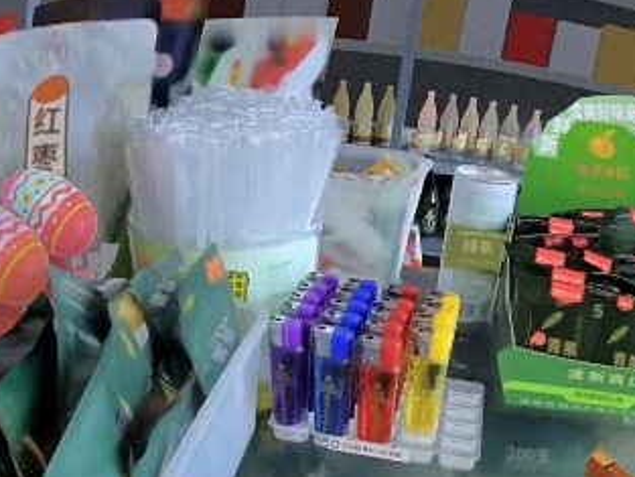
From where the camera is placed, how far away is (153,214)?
35.6 cm

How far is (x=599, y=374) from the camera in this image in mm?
359

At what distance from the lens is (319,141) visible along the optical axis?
1.158 ft

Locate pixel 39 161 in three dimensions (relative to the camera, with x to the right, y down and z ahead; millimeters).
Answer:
(-215, -67, 421)

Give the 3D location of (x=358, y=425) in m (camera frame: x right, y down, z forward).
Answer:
(0.022, 0.108, 0.329)

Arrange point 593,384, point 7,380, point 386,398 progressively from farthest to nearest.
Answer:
point 593,384
point 386,398
point 7,380

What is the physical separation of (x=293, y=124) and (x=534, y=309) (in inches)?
7.76

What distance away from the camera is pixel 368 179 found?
46.3 centimetres

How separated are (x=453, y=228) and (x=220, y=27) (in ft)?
1.04

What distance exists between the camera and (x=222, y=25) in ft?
1.89

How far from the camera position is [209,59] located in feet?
1.93

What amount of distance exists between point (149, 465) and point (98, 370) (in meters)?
0.04

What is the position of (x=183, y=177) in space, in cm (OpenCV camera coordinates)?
(-7.9, -3.7, 33.8)

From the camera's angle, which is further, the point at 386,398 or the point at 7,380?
the point at 386,398

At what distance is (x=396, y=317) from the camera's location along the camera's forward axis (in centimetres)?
33.5

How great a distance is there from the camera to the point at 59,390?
197 millimetres

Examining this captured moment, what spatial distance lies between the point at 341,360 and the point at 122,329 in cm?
12.8

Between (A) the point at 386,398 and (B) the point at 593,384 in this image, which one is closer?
(A) the point at 386,398

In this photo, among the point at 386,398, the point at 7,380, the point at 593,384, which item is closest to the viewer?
the point at 7,380

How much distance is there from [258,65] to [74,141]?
9.11 inches

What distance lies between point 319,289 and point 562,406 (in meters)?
0.19

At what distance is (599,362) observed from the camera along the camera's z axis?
36.4cm
